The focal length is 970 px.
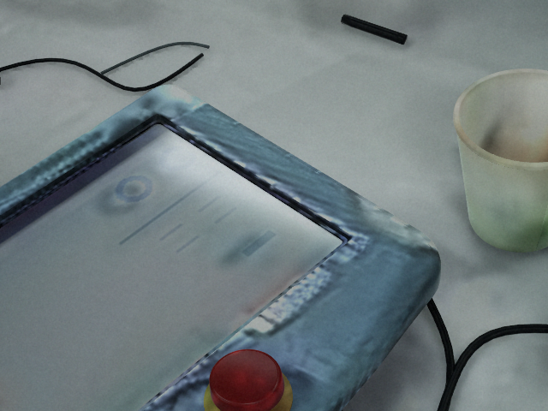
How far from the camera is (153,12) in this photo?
0.709m

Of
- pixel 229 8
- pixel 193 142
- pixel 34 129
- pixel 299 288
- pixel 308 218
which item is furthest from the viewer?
pixel 229 8

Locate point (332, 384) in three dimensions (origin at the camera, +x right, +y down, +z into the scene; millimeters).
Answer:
(26, 79, 426)

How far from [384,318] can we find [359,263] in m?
0.037

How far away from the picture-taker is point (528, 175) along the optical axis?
0.460m

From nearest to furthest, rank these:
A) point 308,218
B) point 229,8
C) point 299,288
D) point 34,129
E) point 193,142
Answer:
point 299,288
point 308,218
point 193,142
point 34,129
point 229,8

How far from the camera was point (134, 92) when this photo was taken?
64.5 cm

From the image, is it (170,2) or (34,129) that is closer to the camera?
(34,129)

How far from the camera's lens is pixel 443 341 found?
1.544 feet

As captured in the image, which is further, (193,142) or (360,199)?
(193,142)

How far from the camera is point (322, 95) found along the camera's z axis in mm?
624

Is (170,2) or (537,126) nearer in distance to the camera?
(537,126)

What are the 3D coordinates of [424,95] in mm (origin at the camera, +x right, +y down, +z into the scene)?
(95, -70, 614)

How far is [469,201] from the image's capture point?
20.10 inches

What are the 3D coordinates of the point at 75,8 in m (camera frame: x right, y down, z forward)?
(-0.148, -0.148, 0.723)

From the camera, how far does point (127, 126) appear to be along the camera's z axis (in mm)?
565

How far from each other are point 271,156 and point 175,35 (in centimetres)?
19.0

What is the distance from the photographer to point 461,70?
627 millimetres

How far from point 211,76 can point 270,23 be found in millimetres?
68

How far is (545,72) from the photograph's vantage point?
0.500 metres

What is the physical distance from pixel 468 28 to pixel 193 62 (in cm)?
18.8

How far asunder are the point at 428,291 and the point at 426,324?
31 mm

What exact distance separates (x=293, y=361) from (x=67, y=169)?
0.616 ft
